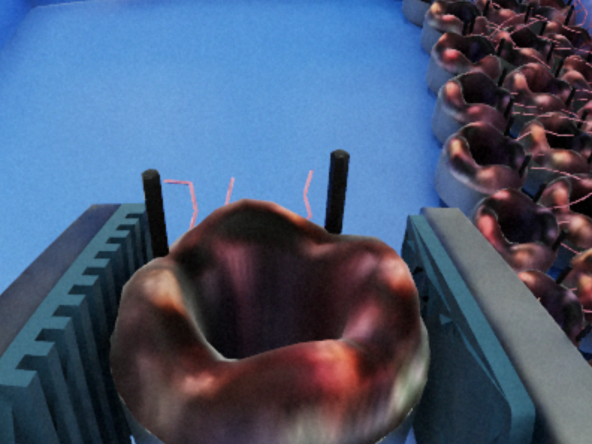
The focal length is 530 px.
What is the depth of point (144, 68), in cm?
25.6
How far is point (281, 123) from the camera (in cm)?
23.3
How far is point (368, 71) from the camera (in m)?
0.257
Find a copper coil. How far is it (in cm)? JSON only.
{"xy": [296, 328], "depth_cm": 6.8}
